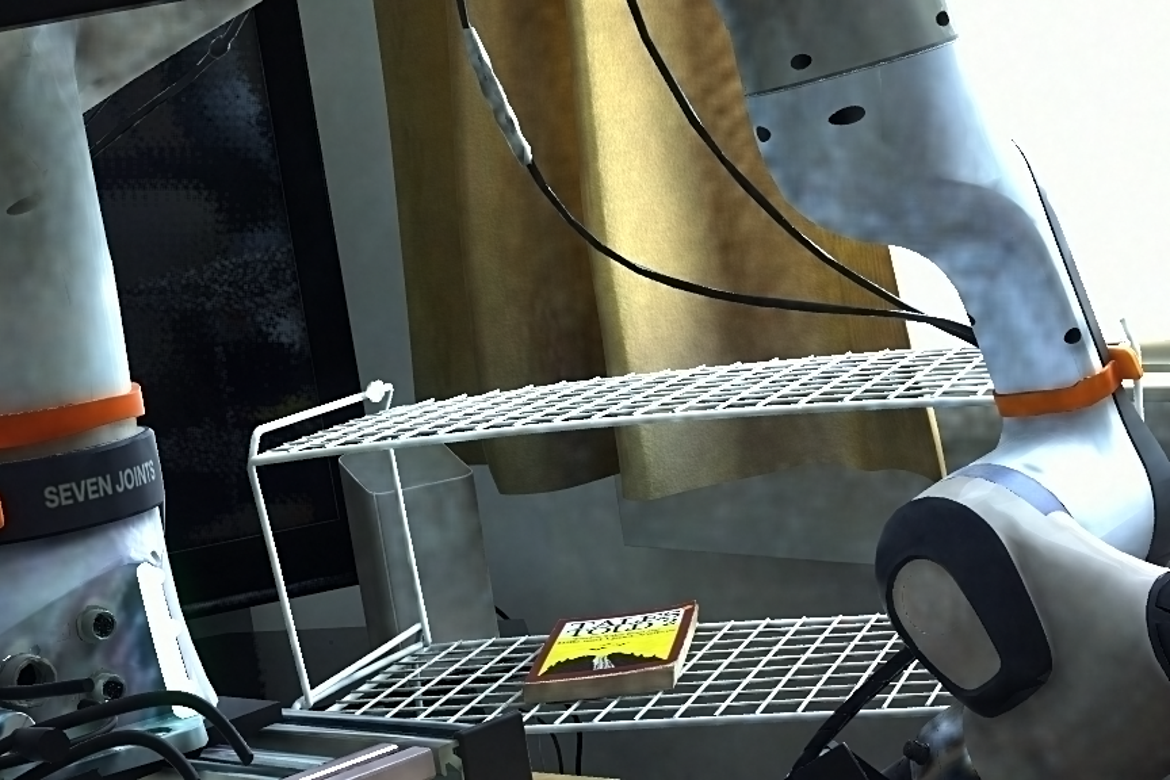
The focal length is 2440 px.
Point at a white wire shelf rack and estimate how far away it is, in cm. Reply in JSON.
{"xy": [824, 622], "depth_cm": 176.0}
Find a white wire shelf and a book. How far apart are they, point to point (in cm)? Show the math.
White wire shelf: pixel (366, 425), depth ≈ 171.7 cm
Book: pixel (615, 668), depth ≈ 162.9 cm
Offset in the image plane ≈ 23.4 cm
Depth offset = 171.7 - 162.9 = 8.8 cm
Straight-line distance = √(offset in the image plane² + depth offset²) = √(23.4² + 8.8²) = 25.0 cm
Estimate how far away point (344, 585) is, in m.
2.33
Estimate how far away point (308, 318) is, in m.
2.29
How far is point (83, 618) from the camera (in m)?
1.09
